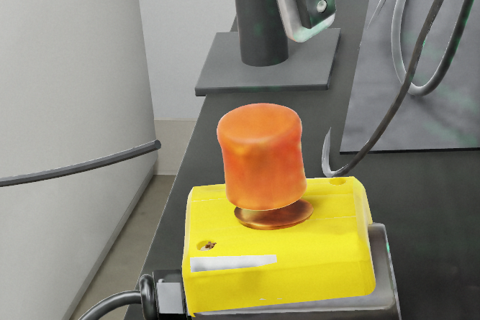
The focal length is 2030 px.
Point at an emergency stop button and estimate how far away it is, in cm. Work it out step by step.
Pixel: (273, 185)
Endpoints: (256, 103), (268, 209)
Size in pixels = √((268 - 256)² + (209 - 103)²) = 107 px
True size ≈ 4.7 cm
Distance = focal length · true size / size in pixels = 2030 · 4.7 / 107 = 89.2 cm
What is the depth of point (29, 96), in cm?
239.0
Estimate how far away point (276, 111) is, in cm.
85.9
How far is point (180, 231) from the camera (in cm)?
98.5
